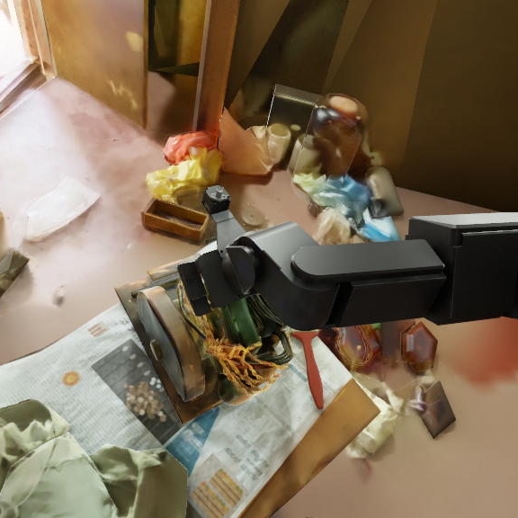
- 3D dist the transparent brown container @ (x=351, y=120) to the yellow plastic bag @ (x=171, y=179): 2.9ft
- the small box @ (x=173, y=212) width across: 0.4ft
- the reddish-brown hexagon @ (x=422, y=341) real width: 0.5ft
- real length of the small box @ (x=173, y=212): 0.9ft
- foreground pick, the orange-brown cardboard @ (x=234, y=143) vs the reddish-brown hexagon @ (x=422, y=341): The reddish-brown hexagon
